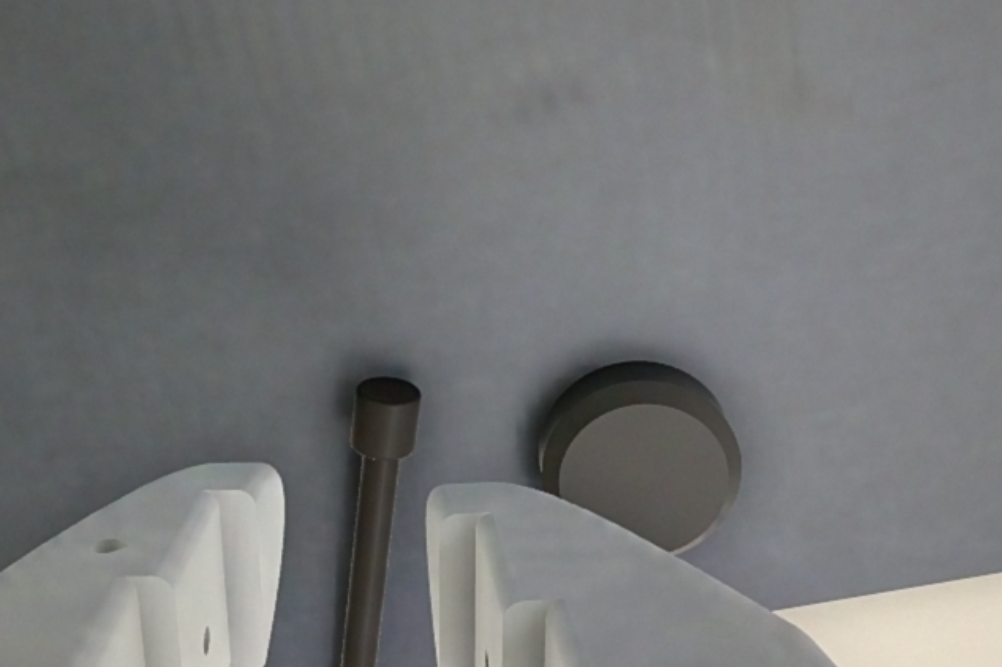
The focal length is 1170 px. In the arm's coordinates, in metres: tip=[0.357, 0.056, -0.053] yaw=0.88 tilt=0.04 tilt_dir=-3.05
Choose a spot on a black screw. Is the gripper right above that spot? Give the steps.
Black screw: at (383, 449)
Going straight down, the gripper lands at: (500, 374)
Error right in the image ~ -0.009 m
Error up in the image ~ -0.005 m
Image right, in the arm's axes = (cos(yaw), sin(yaw)) = (cos(0.88), sin(0.88)) = (0.637, 0.771)
Image up, in the arm's axes = (-sin(yaw), cos(yaw)) = (-0.771, 0.637)
Move = error right * image right + error up * image up = -0.009 * (0.637, 0.771) + (-0.005) * (-0.771, 0.637) = (-0.002, -0.010) m
Target = tip + move = (0.357, 0.056) + (-0.002, -0.010) = (0.355, 0.046) m
Distance to move = sqrt((-0.002)**2 + (-0.010)**2) = 0.010 m
Lined up (within 0.02 m)? 0.010 < 0.02, so yes
